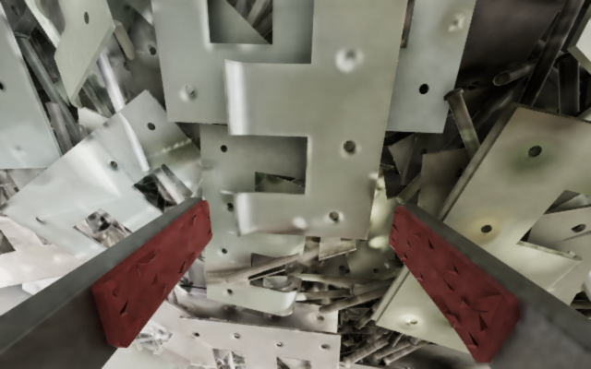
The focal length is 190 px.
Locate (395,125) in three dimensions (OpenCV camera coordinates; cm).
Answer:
(3.5, -2.1, 6.6)

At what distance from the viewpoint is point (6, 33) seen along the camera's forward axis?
2.95 inches

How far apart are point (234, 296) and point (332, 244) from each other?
6.4cm

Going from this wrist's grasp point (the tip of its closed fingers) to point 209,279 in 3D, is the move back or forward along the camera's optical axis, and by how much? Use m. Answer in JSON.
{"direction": "forward", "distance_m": 0.033}

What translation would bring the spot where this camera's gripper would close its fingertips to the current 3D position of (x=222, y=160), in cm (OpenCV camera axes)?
(-3.4, -2.5, 1.0)

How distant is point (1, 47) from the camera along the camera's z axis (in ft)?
0.25

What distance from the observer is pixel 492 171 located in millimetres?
57

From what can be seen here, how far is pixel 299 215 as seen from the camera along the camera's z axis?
0.240 feet

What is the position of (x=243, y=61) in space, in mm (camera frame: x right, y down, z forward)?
(-17, -41, 63)

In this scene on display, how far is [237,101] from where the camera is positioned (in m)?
0.06

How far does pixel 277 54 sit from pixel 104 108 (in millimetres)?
93

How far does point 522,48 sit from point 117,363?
34.5 cm

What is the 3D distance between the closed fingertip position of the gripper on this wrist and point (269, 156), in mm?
30

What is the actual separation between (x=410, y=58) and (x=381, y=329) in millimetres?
140

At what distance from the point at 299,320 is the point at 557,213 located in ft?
0.42

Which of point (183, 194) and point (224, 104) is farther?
point (183, 194)

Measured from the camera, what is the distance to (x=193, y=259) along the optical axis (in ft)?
0.20

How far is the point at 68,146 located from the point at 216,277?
0.332ft

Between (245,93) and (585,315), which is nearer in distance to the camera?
(245,93)

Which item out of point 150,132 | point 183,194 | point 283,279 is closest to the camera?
point 150,132

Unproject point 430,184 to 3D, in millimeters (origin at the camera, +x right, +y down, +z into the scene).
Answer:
(54, 0, 75)

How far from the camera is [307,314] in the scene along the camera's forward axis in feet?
0.39

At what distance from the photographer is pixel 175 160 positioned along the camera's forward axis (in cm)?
8.7

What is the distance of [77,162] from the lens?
84mm

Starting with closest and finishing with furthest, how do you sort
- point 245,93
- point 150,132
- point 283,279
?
point 245,93 < point 150,132 < point 283,279

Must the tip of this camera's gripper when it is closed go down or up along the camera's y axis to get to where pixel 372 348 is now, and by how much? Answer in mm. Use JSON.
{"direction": "down", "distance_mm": 80}

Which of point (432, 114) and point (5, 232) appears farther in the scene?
point (5, 232)
